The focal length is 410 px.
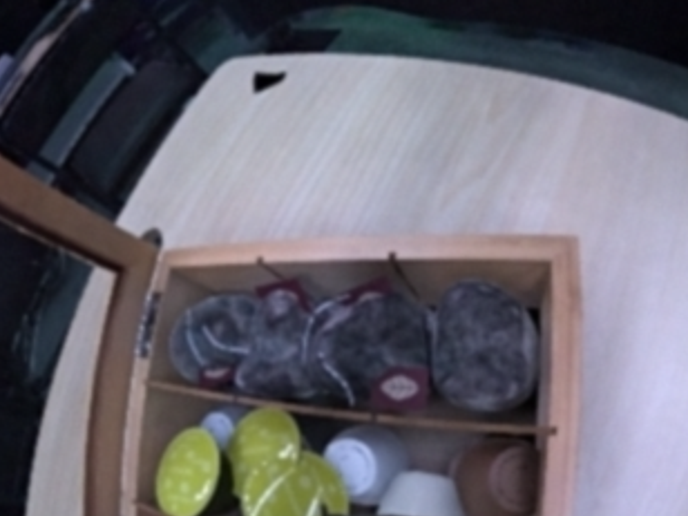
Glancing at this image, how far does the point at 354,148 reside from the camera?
314 mm

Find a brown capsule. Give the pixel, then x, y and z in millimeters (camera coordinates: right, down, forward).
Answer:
(485,485), at (56, 93, 141)

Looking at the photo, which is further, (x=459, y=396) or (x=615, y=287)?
(x=615, y=287)

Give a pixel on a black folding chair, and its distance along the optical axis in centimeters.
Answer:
[88,54], 72.8 centimeters

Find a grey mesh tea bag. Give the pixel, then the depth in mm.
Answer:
[490,354], 164 mm

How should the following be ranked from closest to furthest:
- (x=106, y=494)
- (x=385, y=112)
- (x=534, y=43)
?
(x=106, y=494)
(x=385, y=112)
(x=534, y=43)

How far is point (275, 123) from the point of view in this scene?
1.196 ft

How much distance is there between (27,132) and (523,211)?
0.99 meters

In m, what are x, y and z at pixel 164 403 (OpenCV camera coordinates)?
(-0.110, 0.081, 0.217)

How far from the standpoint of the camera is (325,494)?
17.1cm

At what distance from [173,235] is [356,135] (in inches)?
7.34

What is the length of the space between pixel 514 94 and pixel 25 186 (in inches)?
12.65

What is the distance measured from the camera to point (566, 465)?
0.12 metres

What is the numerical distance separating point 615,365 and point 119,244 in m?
0.29

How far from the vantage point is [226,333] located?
0.683ft

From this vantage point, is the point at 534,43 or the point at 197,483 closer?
the point at 197,483

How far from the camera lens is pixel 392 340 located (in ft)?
0.59

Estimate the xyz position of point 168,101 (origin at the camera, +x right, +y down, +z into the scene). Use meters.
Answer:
(-0.452, -0.400, 0.932)

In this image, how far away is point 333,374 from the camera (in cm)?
17.7

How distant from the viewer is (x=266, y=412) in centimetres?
21.1
